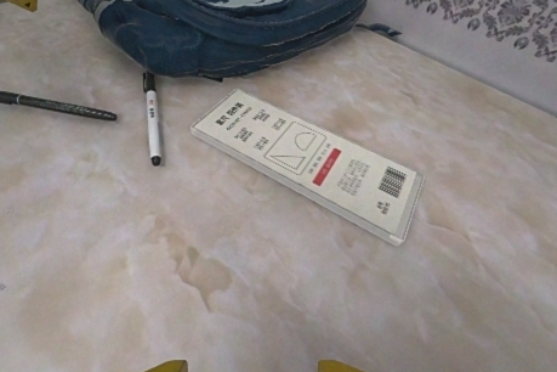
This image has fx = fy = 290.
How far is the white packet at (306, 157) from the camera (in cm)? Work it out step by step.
Actual span ~ 20.3 cm
Endpoints: (209, 109), (413, 211)
Apparent span = sqrt((413 - 209)**2 + (211 - 109)**2) = 228 px
Depth = focal length * actual span / apparent span = 290 * 20.3 / 228 = 25.8 cm
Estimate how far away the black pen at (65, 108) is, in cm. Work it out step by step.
Actual span ~ 10.1 cm
Endpoints: (17, 99), (117, 118)
Apparent span = sqrt((117 - 17)**2 + (118 - 99)**2) = 102 px
Depth = focal length * actual span / apparent span = 290 * 10.1 / 102 = 28.7 cm
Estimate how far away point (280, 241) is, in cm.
21.6
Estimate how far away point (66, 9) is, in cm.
42.8
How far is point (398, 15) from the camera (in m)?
0.45
